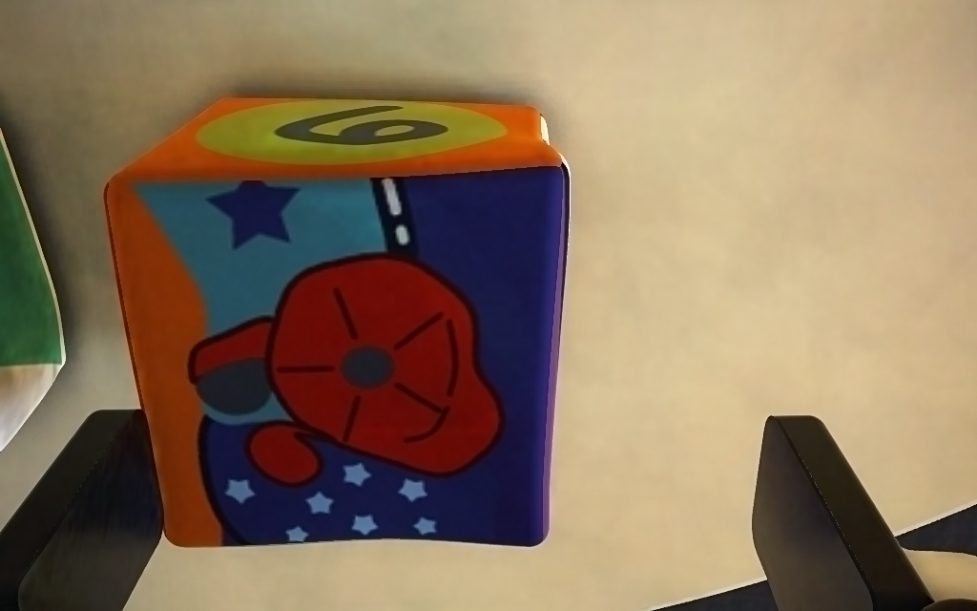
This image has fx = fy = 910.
Query: Determine the left-right offset of the point at [578, 233] from the fingertips. Say it as you would aloud.
Result: Right by twenty-eight millimetres.
Query: hmm, the point at [34, 109]... left of my hand or right?
Result: Left.
Query: Does the hand have to go higher or lower in its camera image to point at the point at [34, 109]?
Result: Up.
Query: The point at [642, 311], left or right of the fingertips, and how much? Say it as you would aloud.
Result: Right by forty-seven millimetres.
Query: How far forward must the end effector still travel before its fingertips draw even with the point at [34, 109]? Say it as you would aloud.
Result: One hundred four millimetres.
